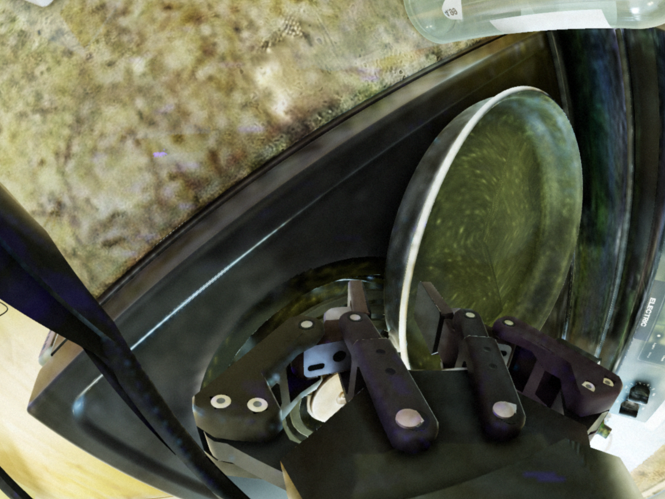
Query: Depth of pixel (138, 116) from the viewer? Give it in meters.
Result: 0.168 m
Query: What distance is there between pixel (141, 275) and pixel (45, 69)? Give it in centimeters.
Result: 15.1 cm
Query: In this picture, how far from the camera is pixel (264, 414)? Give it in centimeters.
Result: 7.1 cm
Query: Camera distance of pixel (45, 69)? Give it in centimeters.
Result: 12.5 cm
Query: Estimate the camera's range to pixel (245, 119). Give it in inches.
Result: 8.0 in
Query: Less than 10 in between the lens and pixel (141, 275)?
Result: Yes
